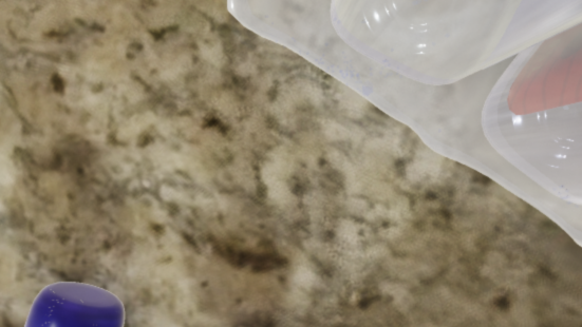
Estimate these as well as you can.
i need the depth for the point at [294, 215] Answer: 190 millimetres.
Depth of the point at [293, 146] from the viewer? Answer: 191 millimetres.
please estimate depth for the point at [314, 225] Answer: 190 millimetres.
